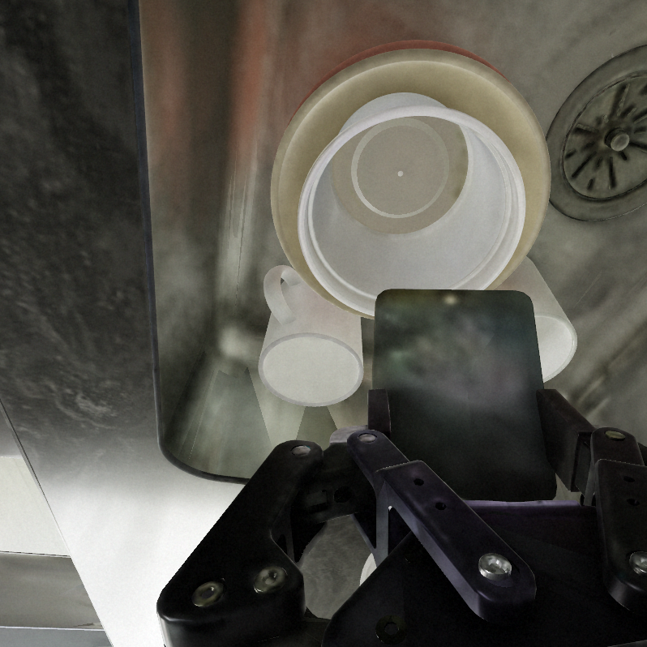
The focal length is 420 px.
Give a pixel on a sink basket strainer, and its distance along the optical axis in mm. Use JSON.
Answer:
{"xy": [626, 138], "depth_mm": 295}

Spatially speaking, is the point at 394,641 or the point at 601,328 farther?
the point at 601,328

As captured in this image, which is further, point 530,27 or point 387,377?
point 530,27

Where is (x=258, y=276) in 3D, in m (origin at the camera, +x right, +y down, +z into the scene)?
(-0.050, -0.034, 0.376)

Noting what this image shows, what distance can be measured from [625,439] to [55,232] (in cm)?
22.3

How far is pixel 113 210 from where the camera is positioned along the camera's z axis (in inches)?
7.42

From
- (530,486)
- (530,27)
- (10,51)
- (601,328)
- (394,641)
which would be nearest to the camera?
(394,641)

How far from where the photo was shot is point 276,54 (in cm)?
27.8

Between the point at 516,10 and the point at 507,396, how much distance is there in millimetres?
233

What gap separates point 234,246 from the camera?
355 mm

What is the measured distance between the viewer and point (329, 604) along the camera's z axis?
50.5 centimetres

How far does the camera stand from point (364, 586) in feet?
0.231

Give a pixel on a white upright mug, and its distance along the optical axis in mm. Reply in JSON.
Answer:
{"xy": [293, 349], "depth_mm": 384}

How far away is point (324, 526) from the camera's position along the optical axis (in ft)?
0.378

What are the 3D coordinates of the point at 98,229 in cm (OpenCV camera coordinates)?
(-8.9, -3.5, 19.4)

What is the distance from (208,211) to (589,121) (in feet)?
0.886

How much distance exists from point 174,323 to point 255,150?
0.432 ft

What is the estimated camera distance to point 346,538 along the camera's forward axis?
378 mm

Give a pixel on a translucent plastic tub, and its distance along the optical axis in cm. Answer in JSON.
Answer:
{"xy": [426, 222], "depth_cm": 30.2}

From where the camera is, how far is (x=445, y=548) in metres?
0.069
